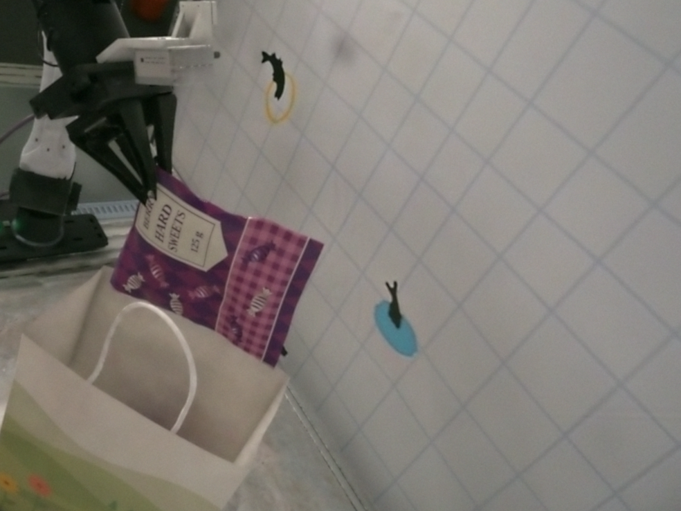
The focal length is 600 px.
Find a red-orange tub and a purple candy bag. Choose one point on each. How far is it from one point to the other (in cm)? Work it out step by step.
Red-orange tub: pixel (151, 3), depth ≈ 160.9 cm
Purple candy bag: pixel (265, 257), depth ≈ 44.2 cm
Offset across the image ≈ 74.6 cm
Depth offset = 160.9 - 44.2 = 116.7 cm
Distance = √(offset across the image² + depth offset²) = √(74.6² + 116.7²) = 138.5 cm
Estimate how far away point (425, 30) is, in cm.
71.1
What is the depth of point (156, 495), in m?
0.516
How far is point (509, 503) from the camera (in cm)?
69.3
